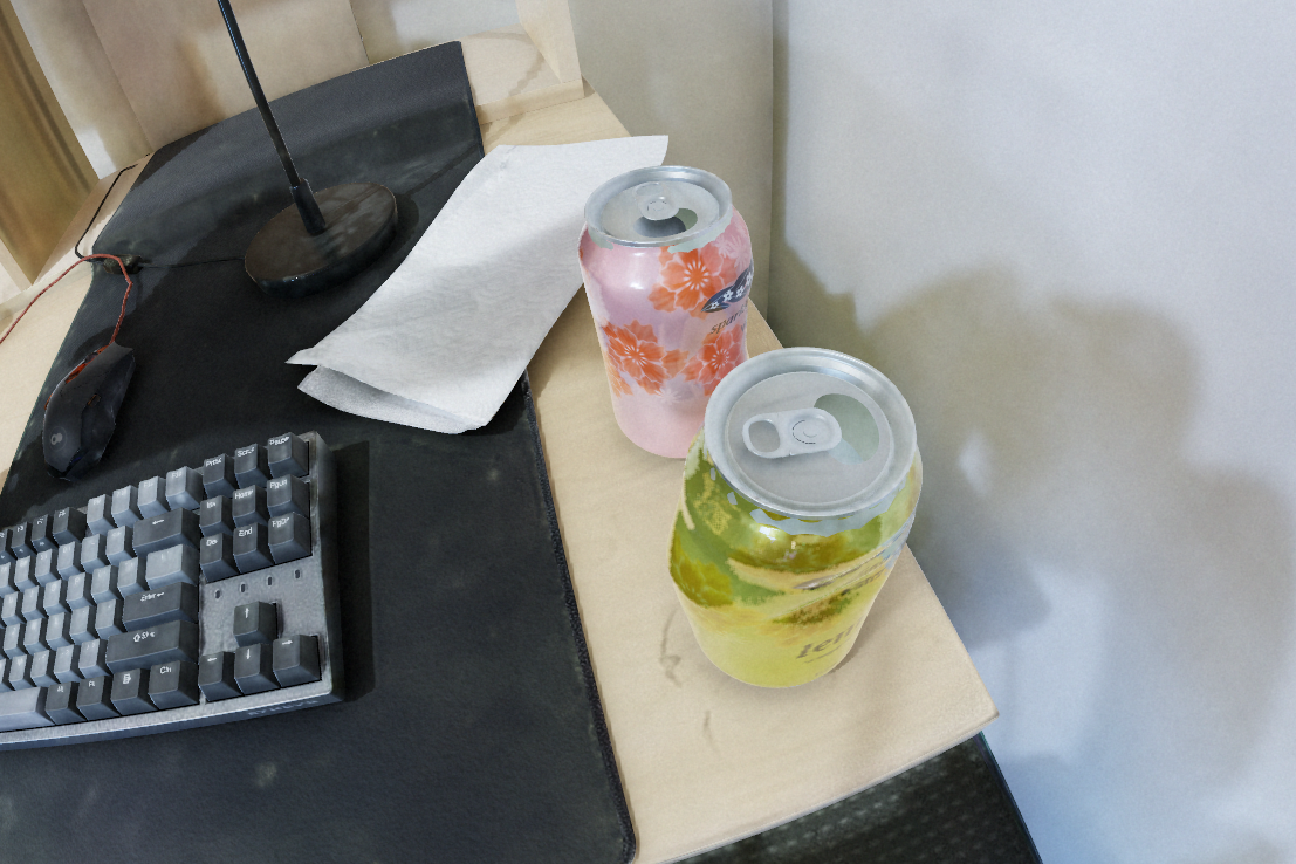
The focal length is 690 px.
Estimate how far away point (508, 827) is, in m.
0.215
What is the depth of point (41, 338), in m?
0.491
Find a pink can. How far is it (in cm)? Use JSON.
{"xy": [680, 304], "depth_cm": 23.6}
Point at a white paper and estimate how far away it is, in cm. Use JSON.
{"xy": [509, 214], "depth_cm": 46.2}
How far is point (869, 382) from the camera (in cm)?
17.6
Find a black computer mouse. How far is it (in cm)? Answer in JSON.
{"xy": [94, 392], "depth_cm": 36.7}
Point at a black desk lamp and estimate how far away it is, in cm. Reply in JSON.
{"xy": [364, 227], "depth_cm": 44.6}
